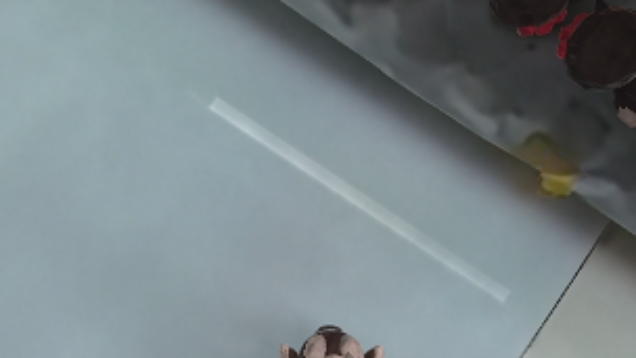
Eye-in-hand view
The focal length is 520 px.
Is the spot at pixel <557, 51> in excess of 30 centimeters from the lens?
No
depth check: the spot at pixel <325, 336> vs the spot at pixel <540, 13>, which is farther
The spot at pixel <540, 13>
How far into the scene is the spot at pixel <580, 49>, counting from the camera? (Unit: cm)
15.2 centimeters
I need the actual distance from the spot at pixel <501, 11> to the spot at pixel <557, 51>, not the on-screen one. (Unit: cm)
2.1 centimeters
